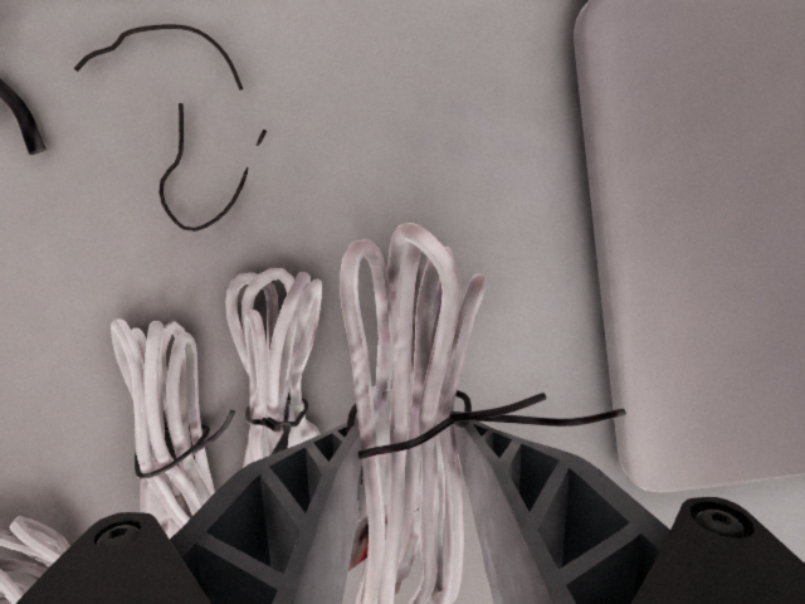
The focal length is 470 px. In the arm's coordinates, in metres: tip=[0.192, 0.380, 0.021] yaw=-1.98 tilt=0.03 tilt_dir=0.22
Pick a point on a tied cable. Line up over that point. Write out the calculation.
Tied cable: pixel (156, 389)
Spot straight below the gripper: (412, 368)
Offset right in the image: about -0.075 m
Offset up in the image: about 0.001 m
Image right, in the arm's axes = (cos(yaw), sin(yaw)) = (cos(-1.98), sin(-1.98)) = (-0.398, -0.917)
Image up, in the arm's axes = (-sin(yaw), cos(yaw)) = (0.917, -0.398)
Move = offset right * image right + offset up * image up = -0.075 * (-0.398, -0.917) + 0.001 * (0.917, -0.398) = (0.031, 0.068) m
Goal = tip + move = (0.192, 0.380) + (0.031, 0.068) = (0.223, 0.448) m
Length of the move = sqrt(0.031^2 + 0.068^2) = 0.075 m
Lined up before the move (within 0.02 m)? 0.075 >= 0.02, so no
